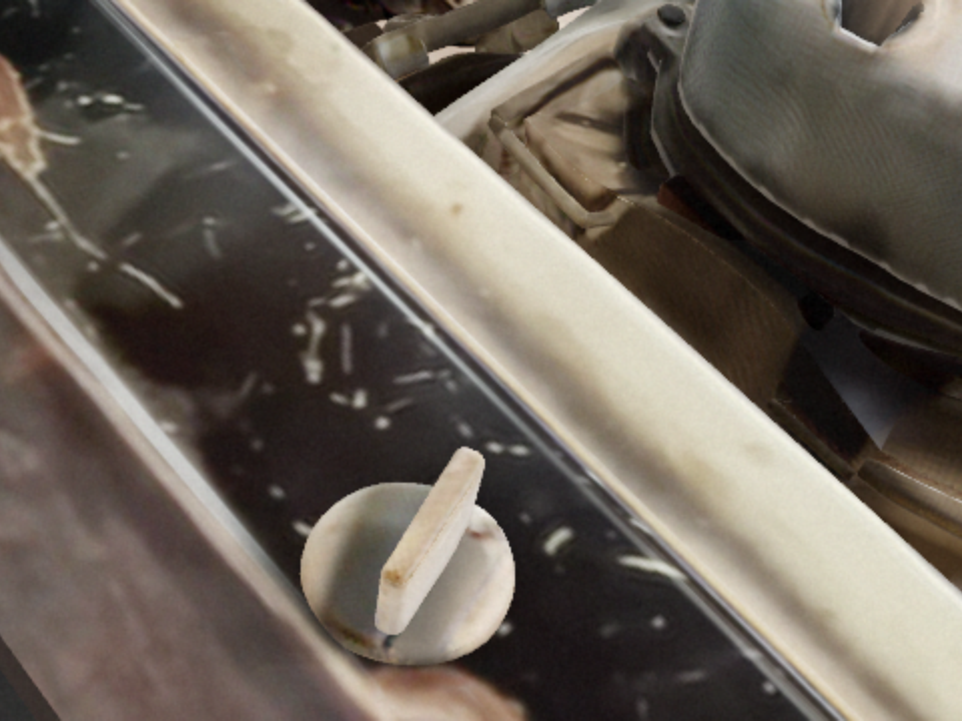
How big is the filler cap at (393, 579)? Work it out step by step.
Physical size ≈ 2.9 cm
Edge pixels: (314, 613), (502, 534)
Apparent size = √((502 - 314)² + (613 - 534)²) = 204 px
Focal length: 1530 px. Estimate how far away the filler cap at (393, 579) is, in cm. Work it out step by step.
Distance from the camera = focal length × physical size / apparent size = 1530 × 2.9 / 204 = 21.8 cm
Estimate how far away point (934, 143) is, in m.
0.376
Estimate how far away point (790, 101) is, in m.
0.398
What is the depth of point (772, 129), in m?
0.409
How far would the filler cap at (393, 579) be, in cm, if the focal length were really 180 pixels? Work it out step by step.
Distance from the camera = focal length × physical size / apparent size = 180 × 2.9 / 204 = 2.6 cm
